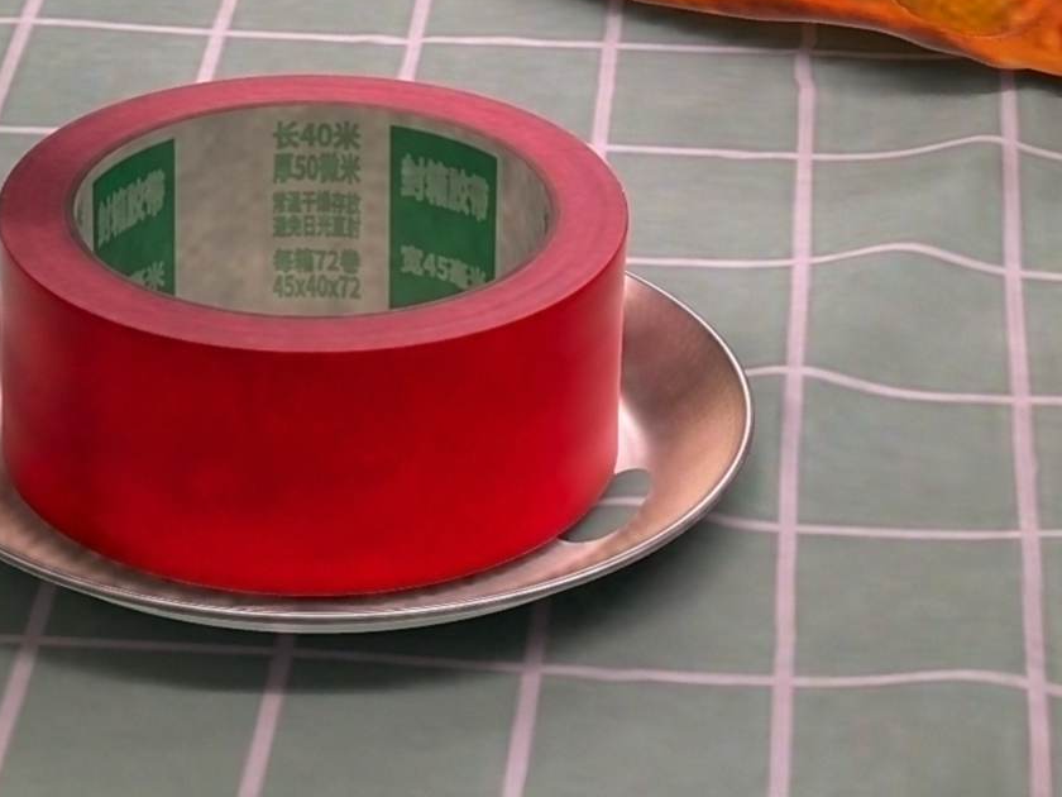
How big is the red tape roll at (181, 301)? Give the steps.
True span ≈ 9.8 cm
Opposite edges: (0, 335), (621, 335)
Span in the image = 621 - 0 = 621 px
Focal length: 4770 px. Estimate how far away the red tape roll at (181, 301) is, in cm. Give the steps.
Depth = focal length * true span / span in the image = 4770 * 9.8 / 621 = 75.3 cm
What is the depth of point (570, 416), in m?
0.747
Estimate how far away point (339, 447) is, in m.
0.726
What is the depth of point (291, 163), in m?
0.801
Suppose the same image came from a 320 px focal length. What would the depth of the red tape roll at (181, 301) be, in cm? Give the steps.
Depth = focal length * true span / span in the image = 320 * 9.8 / 621 = 5.0 cm
